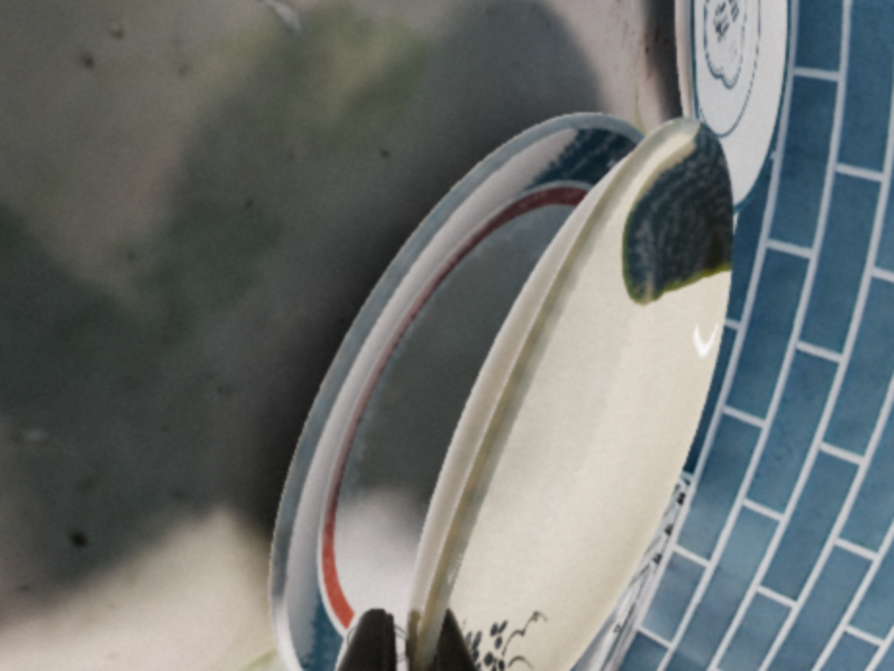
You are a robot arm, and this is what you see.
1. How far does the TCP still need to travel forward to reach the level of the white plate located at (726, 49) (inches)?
It's 7.9 in.
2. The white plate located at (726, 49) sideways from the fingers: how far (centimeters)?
Looks like 14.2 cm to the right.
